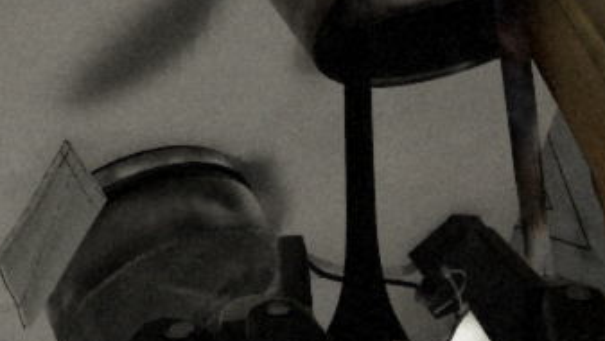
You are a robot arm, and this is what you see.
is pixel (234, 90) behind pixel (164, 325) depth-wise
Yep
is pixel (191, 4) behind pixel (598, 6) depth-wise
Yep
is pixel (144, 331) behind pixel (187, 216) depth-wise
Nope
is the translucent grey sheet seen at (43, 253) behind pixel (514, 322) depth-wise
Yep
